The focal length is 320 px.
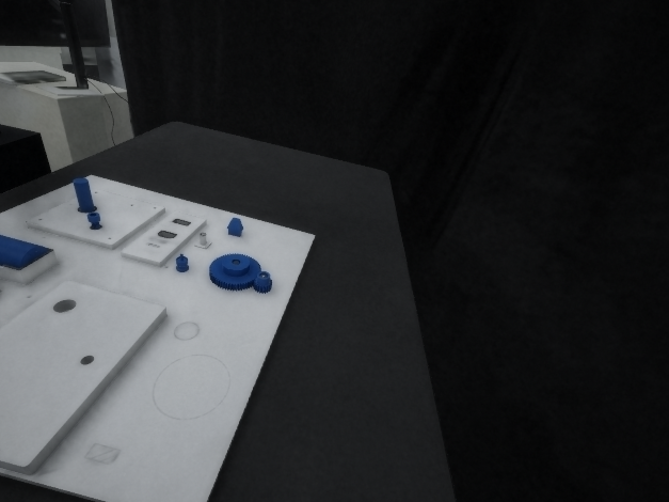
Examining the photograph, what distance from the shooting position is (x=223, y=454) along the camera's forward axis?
241 millimetres

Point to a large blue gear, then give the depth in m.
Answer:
(239, 272), 0.387 m

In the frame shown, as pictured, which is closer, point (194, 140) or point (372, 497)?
point (372, 497)

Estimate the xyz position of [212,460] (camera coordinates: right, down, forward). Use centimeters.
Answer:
(-9.0, 15.5, 23.6)

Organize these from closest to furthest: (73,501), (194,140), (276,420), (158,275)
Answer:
(73,501) → (276,420) → (158,275) → (194,140)

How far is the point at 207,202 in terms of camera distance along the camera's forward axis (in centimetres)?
54.9

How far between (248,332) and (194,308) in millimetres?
67

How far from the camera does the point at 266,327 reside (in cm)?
34.8

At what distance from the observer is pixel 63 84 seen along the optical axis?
5.018 ft

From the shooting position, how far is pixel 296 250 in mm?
478

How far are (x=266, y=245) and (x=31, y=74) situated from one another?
1.840 m

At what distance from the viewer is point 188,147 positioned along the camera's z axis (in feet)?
2.381

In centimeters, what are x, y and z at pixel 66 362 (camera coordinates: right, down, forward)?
(-21.7, 9.0, 25.8)

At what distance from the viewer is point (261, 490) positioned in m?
0.233

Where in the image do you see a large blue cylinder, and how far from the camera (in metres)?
[21, 251], 0.319 metres

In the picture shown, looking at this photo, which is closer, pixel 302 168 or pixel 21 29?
pixel 302 168

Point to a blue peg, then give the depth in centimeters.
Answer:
[86, 203], 42.5 centimeters

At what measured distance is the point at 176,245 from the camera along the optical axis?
0.415 m

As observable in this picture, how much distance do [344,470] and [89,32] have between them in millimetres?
2254

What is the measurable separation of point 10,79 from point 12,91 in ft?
0.193
